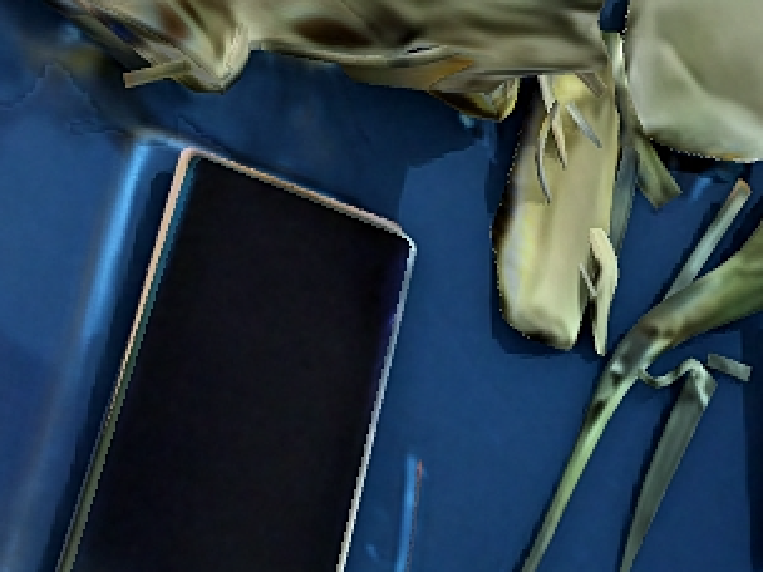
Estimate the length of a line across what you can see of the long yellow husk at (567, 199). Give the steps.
Real span ≈ 3.5 cm
Endpoints: (507, 181), (609, 212)
Apparent span = sqrt((609 - 507)^2 + (212 - 181)^2) = 107 px
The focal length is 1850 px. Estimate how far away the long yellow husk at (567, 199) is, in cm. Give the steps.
Distance = focal length * real span / apparent span = 1850 * 3.5 / 107 = 60.5 cm
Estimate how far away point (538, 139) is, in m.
0.601
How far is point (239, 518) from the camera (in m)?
0.520
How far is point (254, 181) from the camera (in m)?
0.568
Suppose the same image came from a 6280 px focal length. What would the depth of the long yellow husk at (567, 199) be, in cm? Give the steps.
Distance = focal length * real span / apparent span = 6280 * 3.5 / 107 = 205.4 cm
